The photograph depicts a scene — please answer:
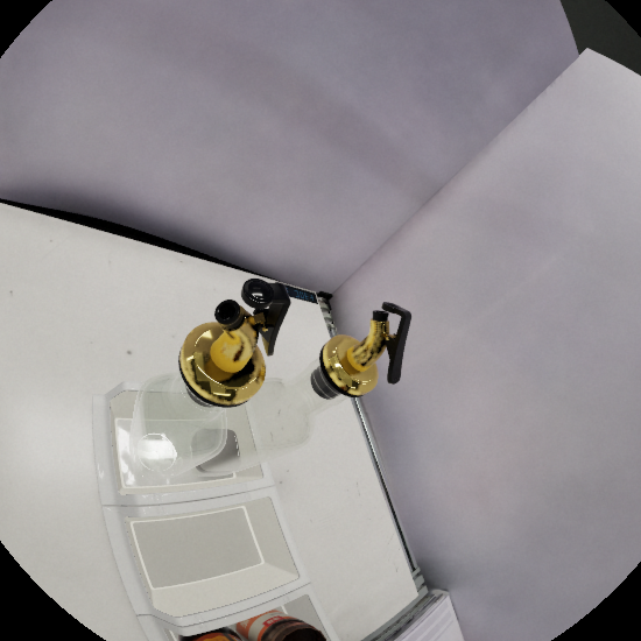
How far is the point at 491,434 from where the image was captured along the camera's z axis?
1.252 ft

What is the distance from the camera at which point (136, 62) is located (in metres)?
0.196

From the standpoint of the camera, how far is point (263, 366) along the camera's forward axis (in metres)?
0.115

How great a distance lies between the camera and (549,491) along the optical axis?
0.915 ft

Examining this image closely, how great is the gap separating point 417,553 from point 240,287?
2.150 feet

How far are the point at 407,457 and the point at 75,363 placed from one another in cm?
57.1

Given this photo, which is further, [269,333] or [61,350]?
[61,350]

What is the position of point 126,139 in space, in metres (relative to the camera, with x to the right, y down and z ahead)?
(-0.299, -0.266, 0.290)

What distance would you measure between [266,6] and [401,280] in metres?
0.548

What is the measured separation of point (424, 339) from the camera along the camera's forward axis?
511 mm

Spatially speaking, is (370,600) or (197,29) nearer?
(197,29)

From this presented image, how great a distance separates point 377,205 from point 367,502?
55.1cm

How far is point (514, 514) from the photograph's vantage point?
310mm

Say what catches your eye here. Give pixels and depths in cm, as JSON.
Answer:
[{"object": "glass condiment bottle", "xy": [174, 418], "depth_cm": 12.4}]

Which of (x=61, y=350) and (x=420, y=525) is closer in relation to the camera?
(x=61, y=350)

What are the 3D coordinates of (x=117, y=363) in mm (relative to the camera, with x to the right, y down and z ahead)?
(-263, 60, 296)

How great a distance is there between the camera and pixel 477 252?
1.458 feet

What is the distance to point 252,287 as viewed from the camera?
0.078m
